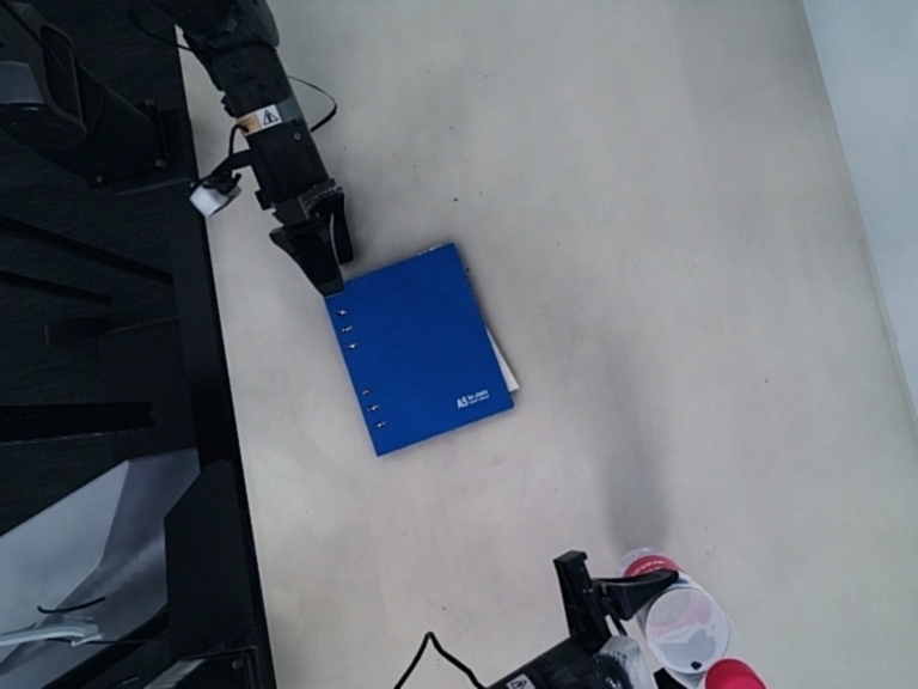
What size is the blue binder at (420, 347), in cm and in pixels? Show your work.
Actual size ≈ 18.7 cm
Opposite edges: (390, 265), (450, 430)
Size in pixels = √((450 - 390)² + (430 - 265)²) = 176 px
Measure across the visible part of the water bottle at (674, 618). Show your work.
Actual size ≈ 6.0 cm
Opposite edges: (645, 641), (708, 593)
Size in pixels = √((708 - 645)² + (641 - 593)²) = 79 px
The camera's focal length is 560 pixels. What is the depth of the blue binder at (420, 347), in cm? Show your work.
Depth = focal length × actual size / size in pixels = 560 × 18.7 / 176 = 59.5 cm
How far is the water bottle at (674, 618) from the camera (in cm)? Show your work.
Depth = focal length × actual size / size in pixels = 560 × 6.0 / 79 = 42.5 cm
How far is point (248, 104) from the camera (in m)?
0.475
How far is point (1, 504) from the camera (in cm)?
144.0
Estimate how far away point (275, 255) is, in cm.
63.4
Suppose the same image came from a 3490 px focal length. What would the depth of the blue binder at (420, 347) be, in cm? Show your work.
Depth = focal length × actual size / size in pixels = 3490 × 18.7 / 176 = 370.8 cm
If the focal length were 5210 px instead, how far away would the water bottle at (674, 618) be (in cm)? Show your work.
Depth = focal length × actual size / size in pixels = 5210 × 6.0 / 79 = 395.7 cm
